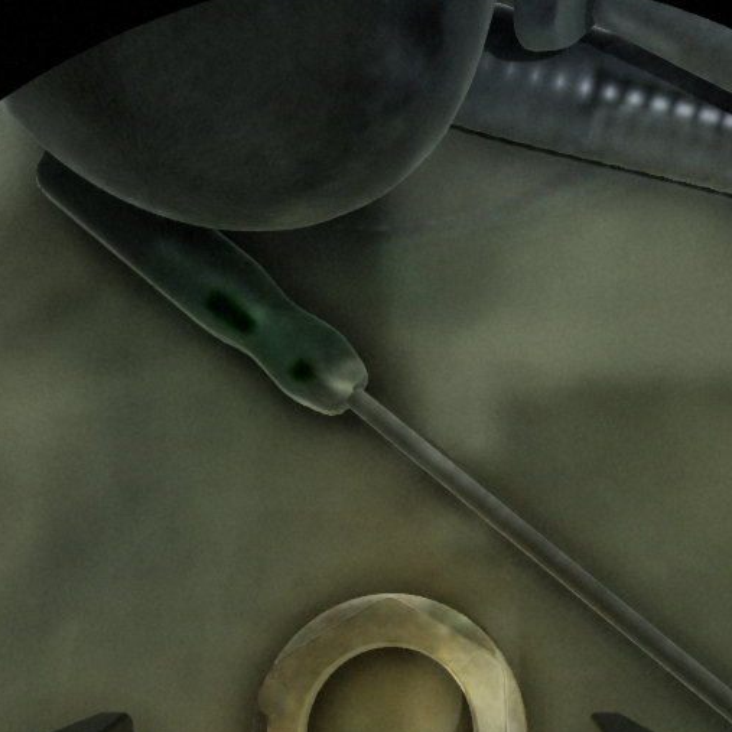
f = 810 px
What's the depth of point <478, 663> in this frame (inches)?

5.1 inches.

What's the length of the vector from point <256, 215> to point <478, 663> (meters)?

0.081 meters.

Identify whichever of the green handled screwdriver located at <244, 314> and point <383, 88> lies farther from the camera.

The green handled screwdriver located at <244, 314>.

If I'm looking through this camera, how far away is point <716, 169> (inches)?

6.4 inches.

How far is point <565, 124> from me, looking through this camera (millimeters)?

166 millimeters.

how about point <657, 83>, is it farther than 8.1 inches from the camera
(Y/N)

N.

